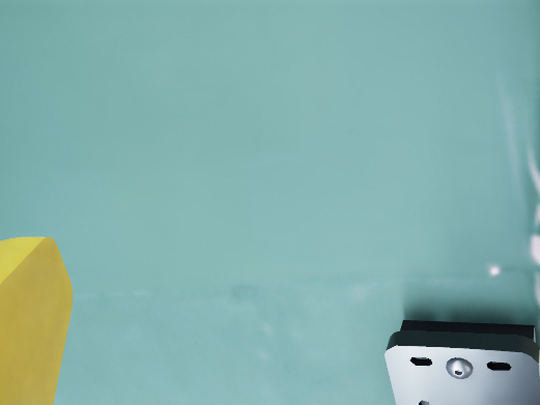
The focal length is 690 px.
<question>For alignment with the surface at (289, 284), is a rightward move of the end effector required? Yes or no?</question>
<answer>no</answer>
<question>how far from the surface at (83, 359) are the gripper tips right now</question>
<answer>0.396 meters</answer>
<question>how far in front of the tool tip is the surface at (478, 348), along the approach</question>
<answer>0.108 meters</answer>
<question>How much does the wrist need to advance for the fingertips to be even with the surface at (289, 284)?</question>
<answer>0.160 meters</answer>
